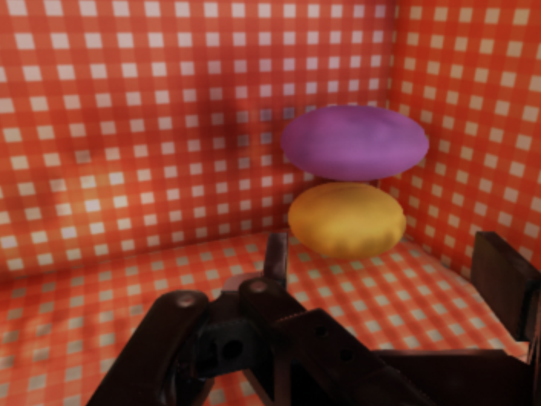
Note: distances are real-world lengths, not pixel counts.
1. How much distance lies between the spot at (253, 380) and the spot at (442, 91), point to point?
Around 13.7 cm.
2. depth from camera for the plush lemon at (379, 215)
Around 18.3 cm.
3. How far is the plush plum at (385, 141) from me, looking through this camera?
Around 16.0 cm.
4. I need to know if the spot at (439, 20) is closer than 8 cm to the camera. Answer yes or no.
No.
